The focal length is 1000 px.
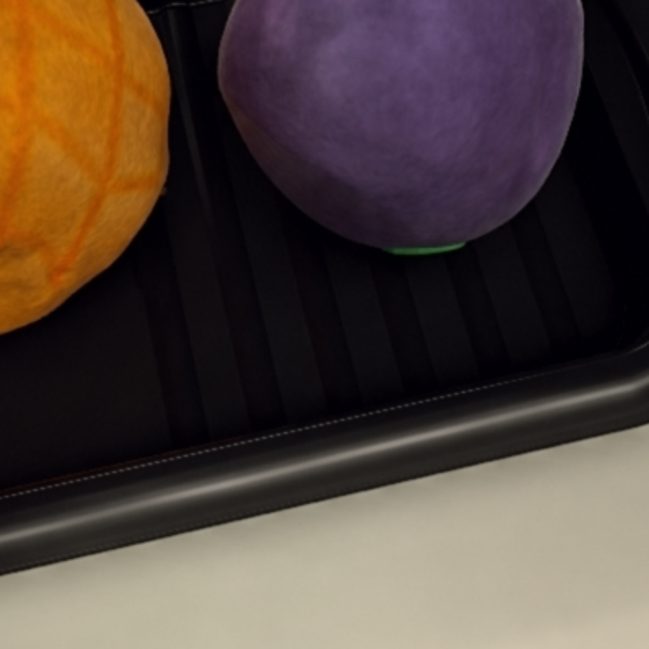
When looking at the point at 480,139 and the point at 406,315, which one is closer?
the point at 480,139

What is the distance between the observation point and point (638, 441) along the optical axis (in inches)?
8.73

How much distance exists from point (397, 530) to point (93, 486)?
2.62 inches

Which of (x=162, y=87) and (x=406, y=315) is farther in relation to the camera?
(x=406, y=315)

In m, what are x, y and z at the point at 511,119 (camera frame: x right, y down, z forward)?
(0.034, -0.037, 0.182)

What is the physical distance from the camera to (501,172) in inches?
7.51

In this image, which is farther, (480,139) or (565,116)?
(565,116)

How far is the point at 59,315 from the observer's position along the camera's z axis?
22.8 centimetres

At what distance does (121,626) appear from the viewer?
206mm

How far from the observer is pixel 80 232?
0.601 feet

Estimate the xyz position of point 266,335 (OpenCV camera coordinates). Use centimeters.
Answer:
(-1.3, 0.2, 22.7)

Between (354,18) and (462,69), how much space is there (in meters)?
0.02

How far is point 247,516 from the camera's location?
18.7 centimetres

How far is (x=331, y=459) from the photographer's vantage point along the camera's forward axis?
188 mm

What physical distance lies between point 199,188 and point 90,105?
2.70 inches

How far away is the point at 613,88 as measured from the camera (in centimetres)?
22.4
